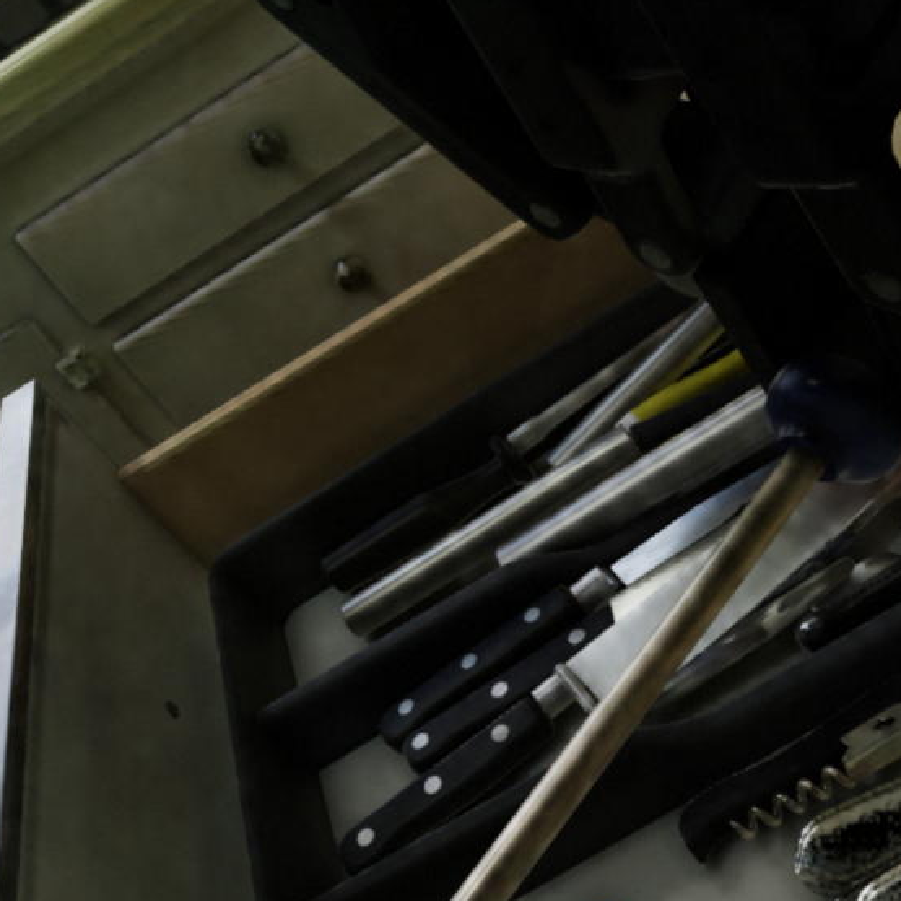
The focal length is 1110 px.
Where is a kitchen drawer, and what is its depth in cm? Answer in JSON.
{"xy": [230, 155], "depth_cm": 97.2}
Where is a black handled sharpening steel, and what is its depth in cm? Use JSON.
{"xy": [415, 532], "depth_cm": 54.8}
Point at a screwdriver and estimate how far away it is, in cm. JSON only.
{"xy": [864, 438], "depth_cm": 15.9}
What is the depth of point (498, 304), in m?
0.559
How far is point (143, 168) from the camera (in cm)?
95.9
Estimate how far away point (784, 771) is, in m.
0.380
